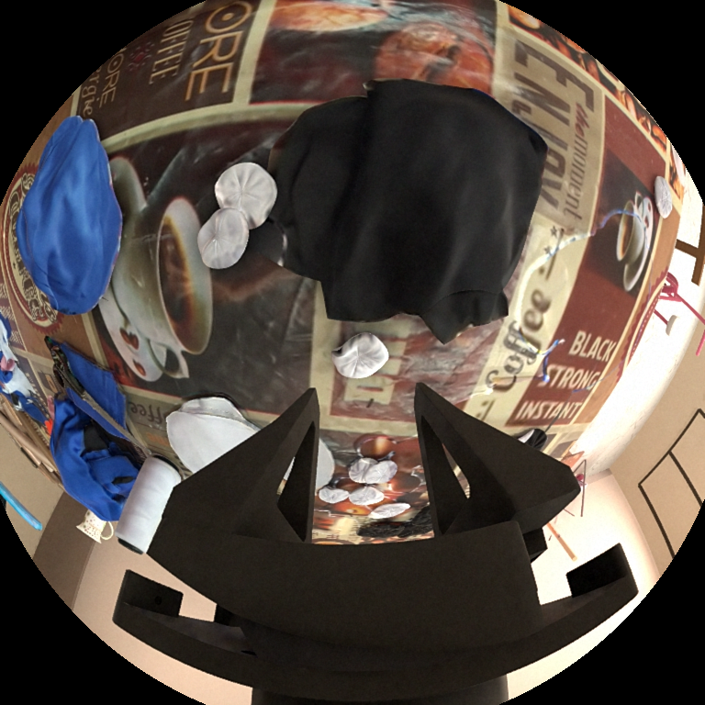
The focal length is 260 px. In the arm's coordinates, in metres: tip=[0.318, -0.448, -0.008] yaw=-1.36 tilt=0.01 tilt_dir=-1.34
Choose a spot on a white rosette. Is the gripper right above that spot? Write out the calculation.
White rosette: at (371, 351)
Going straight down, the gripper lands at: (363, 358)
Gap right in the image ≈ 0.004 m
Gap up in the image ≈ 0.005 m
Image right, in the arm's axes = (cos(yaw), sin(yaw)) = (cos(-1.36), sin(-1.36)) = (0.209, -0.978)
Image up, in the arm's axes = (-sin(yaw), cos(yaw)) = (0.978, 0.209)
Move = gap right × image right + gap up × image up = 0.004 × (0.209, -0.978) + 0.005 × (0.978, 0.209) = (0.006, -0.003) m
Target = tip + move = (0.318, -0.448) + (0.006, -0.003) = (0.324, -0.451) m
Length of the move = √(0.006² + (-0.003)²) = 0.007 m
Lined up (within 0.02 m)? 0.007 < 0.02, so yes
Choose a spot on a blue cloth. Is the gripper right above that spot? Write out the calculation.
Blue cloth: at (90, 232)
Going straight down, the gripper lands at: (363, 358)
Gap right in the image ≈ -0.164 m
Gap up in the image ≈ 0.102 m
Image right, in the arm's axes = (cos(yaw), sin(yaw)) = (cos(-1.36), sin(-1.36)) = (0.209, -0.978)
Image up, in the arm's axes = (-sin(yaw), cos(yaw)) = (0.978, 0.209)
Move = gap right × image right + gap up × image up = -0.164 × (0.209, -0.978) + 0.102 × (0.978, 0.209) = (0.065, 0.182) m
Target = tip + move = (0.318, -0.448) + (0.065, 0.182) = (0.383, -0.266) m
Length of the move = √(0.065² + 0.182²) = 0.193 m
Lined up (within 0.02 m)? 0.193 ≥ 0.02, so no
